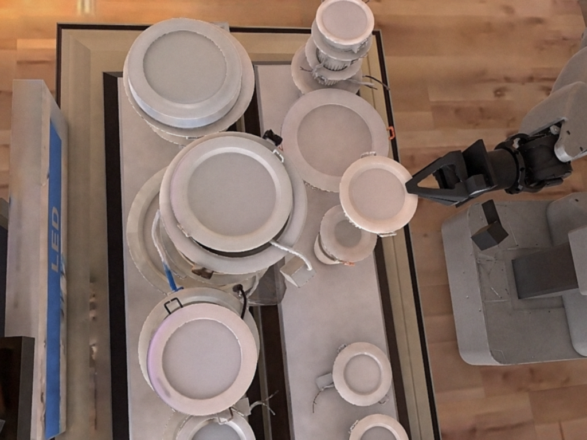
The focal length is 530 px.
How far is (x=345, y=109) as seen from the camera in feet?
2.801

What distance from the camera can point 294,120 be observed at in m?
0.833

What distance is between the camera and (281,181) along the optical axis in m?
0.640

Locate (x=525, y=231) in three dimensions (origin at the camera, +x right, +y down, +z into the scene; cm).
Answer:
(73.3, 3.5, 168.2)

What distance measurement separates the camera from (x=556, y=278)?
4.744ft

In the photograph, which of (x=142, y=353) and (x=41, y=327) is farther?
(x=41, y=327)

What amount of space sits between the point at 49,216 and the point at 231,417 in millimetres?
433

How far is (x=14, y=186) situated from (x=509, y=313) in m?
1.383

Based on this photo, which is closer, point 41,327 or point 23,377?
point 23,377

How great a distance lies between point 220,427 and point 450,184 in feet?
1.389

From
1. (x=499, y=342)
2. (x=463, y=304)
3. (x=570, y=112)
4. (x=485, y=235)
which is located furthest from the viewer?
(x=463, y=304)

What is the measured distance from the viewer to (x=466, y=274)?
167.7 centimetres

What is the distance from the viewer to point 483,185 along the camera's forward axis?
2.265 ft

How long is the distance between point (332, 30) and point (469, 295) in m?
1.141

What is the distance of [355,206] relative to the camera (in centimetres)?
70.1

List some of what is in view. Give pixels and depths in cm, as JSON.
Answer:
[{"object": "long rectangular box", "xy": [31, 156], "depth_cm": 78.0}, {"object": "white recessed downlight", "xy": [382, 188], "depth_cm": 71.3}, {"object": "small white round downlight", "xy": [370, 373], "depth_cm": 81.8}]

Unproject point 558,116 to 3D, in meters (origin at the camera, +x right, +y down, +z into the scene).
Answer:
(0.381, -0.150, 0.768)

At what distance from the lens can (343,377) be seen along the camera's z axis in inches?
31.72
